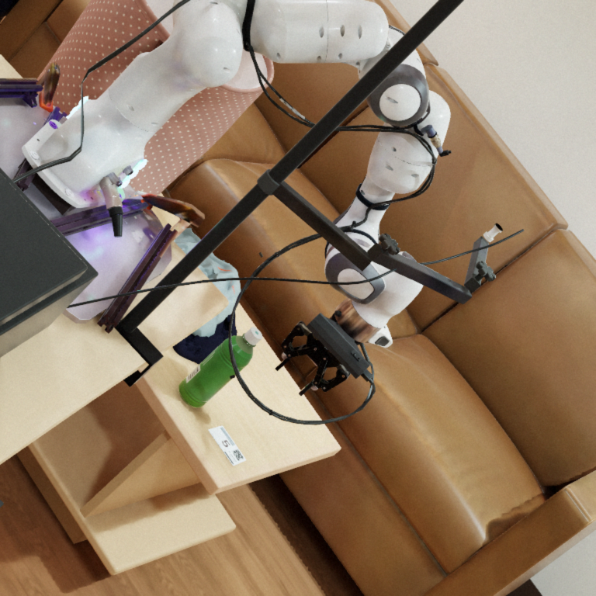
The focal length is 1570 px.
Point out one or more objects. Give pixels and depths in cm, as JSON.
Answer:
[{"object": "green bottle", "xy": [207, 384], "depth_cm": 305.9}, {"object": "card", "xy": [226, 439], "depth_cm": 310.8}]

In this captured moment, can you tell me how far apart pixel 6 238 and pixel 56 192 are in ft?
1.381

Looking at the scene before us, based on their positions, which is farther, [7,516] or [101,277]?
[7,516]

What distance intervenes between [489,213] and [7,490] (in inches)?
61.64

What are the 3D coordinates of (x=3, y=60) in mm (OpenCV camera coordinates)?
(-538, -435, 2876)

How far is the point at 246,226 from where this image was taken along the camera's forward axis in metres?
3.847

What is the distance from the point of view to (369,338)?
2.950 meters

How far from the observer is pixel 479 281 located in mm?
2573

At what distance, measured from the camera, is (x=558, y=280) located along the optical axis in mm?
4111

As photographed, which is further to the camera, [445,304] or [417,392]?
[445,304]

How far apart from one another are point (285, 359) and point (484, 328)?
1230mm

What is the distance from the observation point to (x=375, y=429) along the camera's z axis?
3.710m

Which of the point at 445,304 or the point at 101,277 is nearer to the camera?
the point at 101,277

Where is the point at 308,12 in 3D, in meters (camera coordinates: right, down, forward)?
(0.017, -0.466, 2.564)

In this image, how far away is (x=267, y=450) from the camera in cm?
319.2

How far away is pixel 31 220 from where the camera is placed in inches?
89.15

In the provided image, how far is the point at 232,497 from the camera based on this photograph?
383.7 cm

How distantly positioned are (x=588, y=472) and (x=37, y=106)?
1.890m
